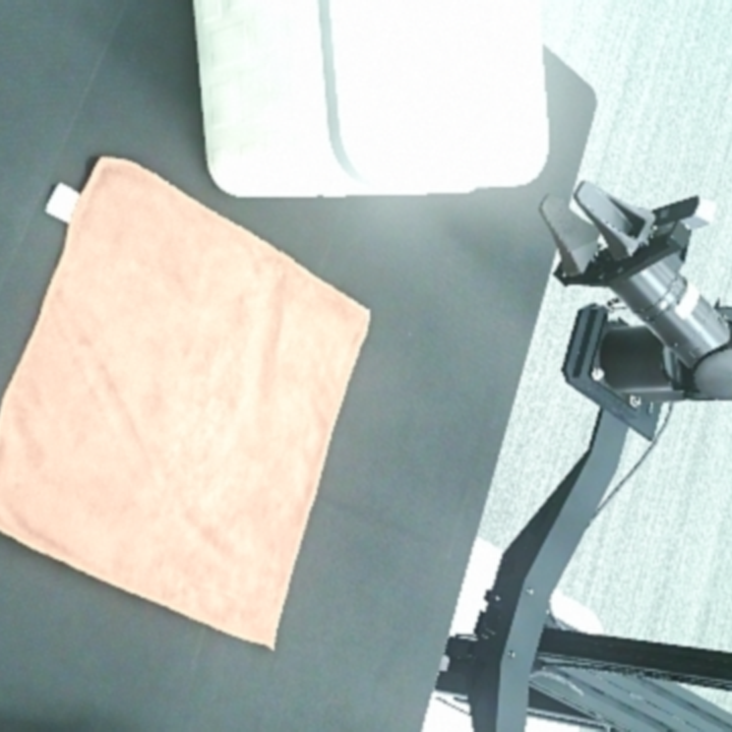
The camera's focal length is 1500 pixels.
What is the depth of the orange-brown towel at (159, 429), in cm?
133.6
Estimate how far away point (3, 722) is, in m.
1.209
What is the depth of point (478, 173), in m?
1.293
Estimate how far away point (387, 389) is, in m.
1.499
